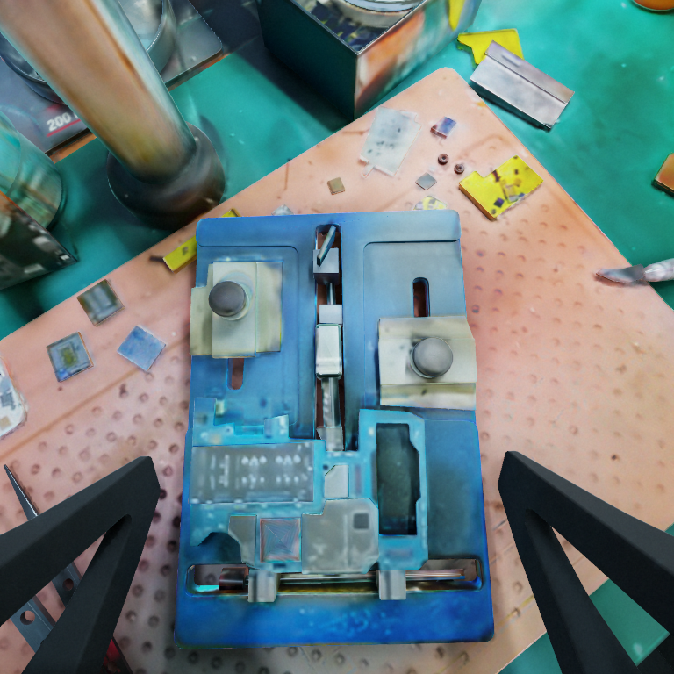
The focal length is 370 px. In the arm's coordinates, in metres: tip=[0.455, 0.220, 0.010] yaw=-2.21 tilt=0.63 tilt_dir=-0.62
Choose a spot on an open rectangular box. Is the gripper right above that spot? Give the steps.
Open rectangular box: pixel (373, 55)
Where the gripper would land: (330, 462)
Gap right in the picture ≈ 0.016 m
Gap up in the picture ≈ 0.135 m
Picture right, in the arm's axes = (cos(yaw), sin(yaw)) = (cos(-2.21), sin(-2.21)) = (-0.597, -0.803)
Picture up, in the arm's axes = (-sin(yaw), cos(yaw)) = (0.803, -0.597)
Move = gap right * picture right + gap up * picture up = 0.016 * (-0.597, -0.803) + 0.135 * (0.803, -0.597) = (0.099, -0.093) m
New position = tip + move = (0.455, 0.220) + (0.099, -0.093) = (0.554, 0.127) m
Distance to move = sqrt(0.099^2 + (-0.093)^2) = 0.136 m
Lined up (within 0.02 m)? 0.136 >= 0.02, so no
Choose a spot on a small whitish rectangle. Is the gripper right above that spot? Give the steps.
Small whitish rectangle: pixel (392, 137)
Where the gripper would land: (330, 462)
Gap right in the picture ≈ 0.024 m
Gap up in the picture ≈ 0.119 m
Picture right, in the arm's axes = (cos(yaw), sin(yaw)) = (cos(-2.21), sin(-2.21)) = (-0.597, -0.803)
Picture up, in the arm's axes = (-sin(yaw), cos(yaw)) = (0.803, -0.597)
Move = gap right * picture right + gap up * picture up = 0.024 * (-0.597, -0.803) + 0.119 * (0.803, -0.597) = (0.081, -0.090) m
New position = tip + move = (0.455, 0.220) + (0.081, -0.090) = (0.536, 0.130) m
Distance to move = sqrt(0.081^2 + (-0.090)^2) = 0.121 m
Lined up (within 0.02 m)? 0.121 >= 0.02, so no
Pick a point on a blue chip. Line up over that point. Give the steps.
Blue chip: pixel (138, 341)
Where the gripper would land: (330, 462)
Gap right in the picture ≈ -0.066 m
Gap up in the picture ≈ 0.040 m
Picture right, in the arm's axes = (cos(yaw), sin(yaw)) = (cos(-2.21), sin(-2.21)) = (-0.597, -0.803)
Picture up, in the arm's axes = (-sin(yaw), cos(yaw)) = (0.803, -0.597)
Move = gap right * picture right + gap up * picture up = -0.066 * (-0.597, -0.803) + 0.040 * (0.803, -0.597) = (0.072, 0.029) m
New position = tip + move = (0.455, 0.220) + (0.072, 0.029) = (0.527, 0.249) m
Distance to move = sqrt(0.072^2 + 0.029^2) = 0.078 m
Lined up before the move (within 0.02 m)? 0.078 >= 0.02, so no
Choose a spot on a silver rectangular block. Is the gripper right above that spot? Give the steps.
Silver rectangular block: pixel (494, 68)
Where the gripper would land: (330, 462)
Gap right in the picture ≈ 0.066 m
Gap up in the picture ≈ 0.150 m
Picture right, in the arm's axes = (cos(yaw), sin(yaw)) = (cos(-2.21), sin(-2.21)) = (-0.597, -0.803)
Picture up, in the arm's axes = (-sin(yaw), cos(yaw)) = (0.803, -0.597)
Move = gap right * picture right + gap up * picture up = 0.066 * (-0.597, -0.803) + 0.150 * (0.803, -0.597) = (0.081, -0.143) m
New position = tip + move = (0.455, 0.220) + (0.081, -0.143) = (0.536, 0.077) m
Distance to move = sqrt(0.081^2 + (-0.143)^2) = 0.164 m
Lined up (within 0.02 m)? 0.164 >= 0.02, so no
